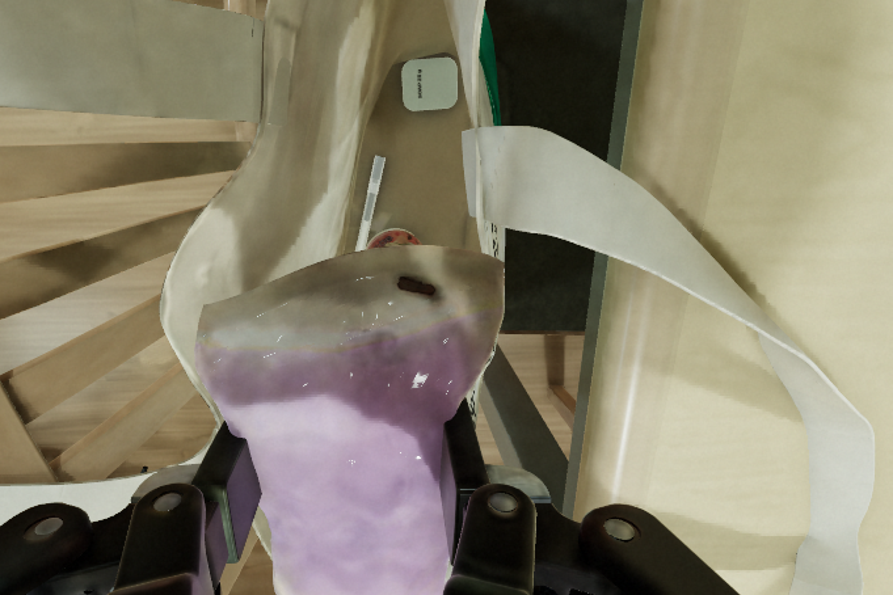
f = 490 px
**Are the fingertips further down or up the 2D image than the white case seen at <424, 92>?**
Down

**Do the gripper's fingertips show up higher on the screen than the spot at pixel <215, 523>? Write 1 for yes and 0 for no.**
1

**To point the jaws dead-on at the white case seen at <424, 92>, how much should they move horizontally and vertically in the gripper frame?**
Right 4.3cm, up 10.9cm

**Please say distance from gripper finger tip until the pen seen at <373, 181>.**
41.6cm

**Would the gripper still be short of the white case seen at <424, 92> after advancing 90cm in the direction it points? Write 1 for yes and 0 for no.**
0

